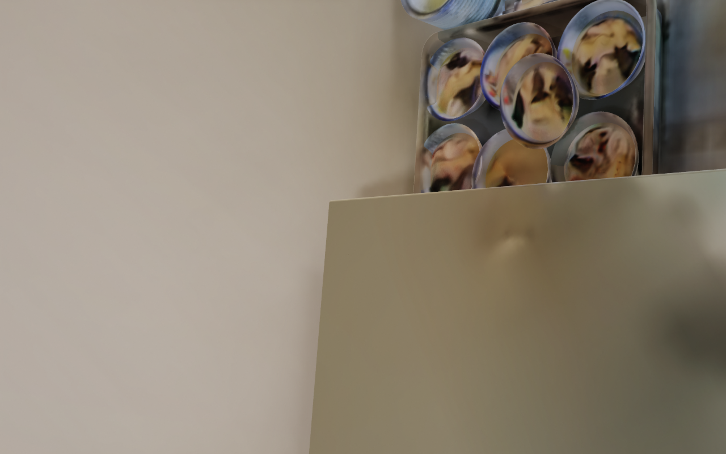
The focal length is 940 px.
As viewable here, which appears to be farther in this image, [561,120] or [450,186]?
[450,186]

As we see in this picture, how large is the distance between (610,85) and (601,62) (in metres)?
0.033

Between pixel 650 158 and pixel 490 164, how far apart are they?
0.853ft

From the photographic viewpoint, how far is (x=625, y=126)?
3.856 ft

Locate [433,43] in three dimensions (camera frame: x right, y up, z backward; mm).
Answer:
(107, 278, -1429)

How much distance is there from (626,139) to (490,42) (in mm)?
303

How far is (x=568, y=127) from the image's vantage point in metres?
1.200

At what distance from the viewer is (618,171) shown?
118.3 cm

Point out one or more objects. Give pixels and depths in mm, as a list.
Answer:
- small bowl (539, 106): 1240 mm

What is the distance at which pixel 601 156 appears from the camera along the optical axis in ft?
3.962

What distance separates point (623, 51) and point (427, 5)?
317mm

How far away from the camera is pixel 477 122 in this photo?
141.4 centimetres

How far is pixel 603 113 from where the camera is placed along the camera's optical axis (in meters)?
1.200

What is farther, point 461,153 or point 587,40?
point 461,153

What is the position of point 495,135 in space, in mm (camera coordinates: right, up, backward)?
(186, 128, -1316)

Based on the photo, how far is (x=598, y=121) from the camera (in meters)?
1.221

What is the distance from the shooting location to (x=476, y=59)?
1382 millimetres
